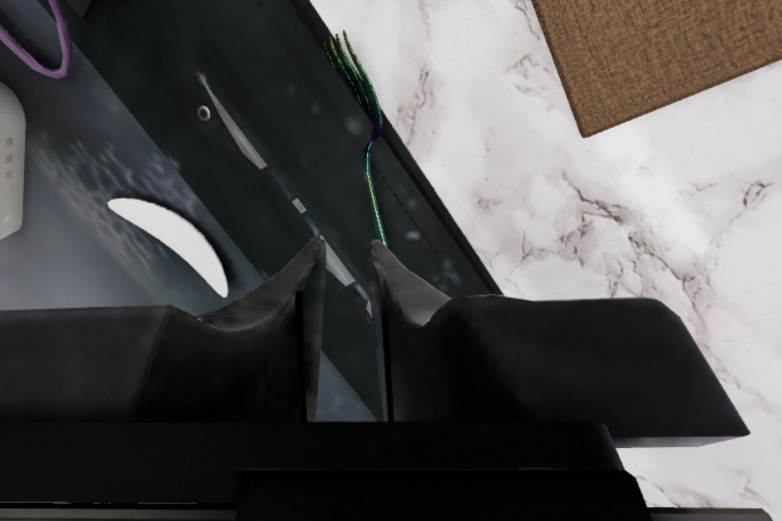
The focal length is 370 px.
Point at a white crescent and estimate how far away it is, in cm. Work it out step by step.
Location: (139, 210)
Edges: (128, 198), (225, 274)
Size in pixels = √((225 - 128)² + (274 - 198)²) = 123 px
Real size ≈ 9.0 cm
Distance = focal length × real size / size in pixels = 370 × 9.0 / 123 = 27.1 cm
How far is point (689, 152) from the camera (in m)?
0.173
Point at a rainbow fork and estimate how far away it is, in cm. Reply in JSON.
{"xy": [375, 107], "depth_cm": 20.3}
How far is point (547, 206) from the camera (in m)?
0.200
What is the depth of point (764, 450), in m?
0.216
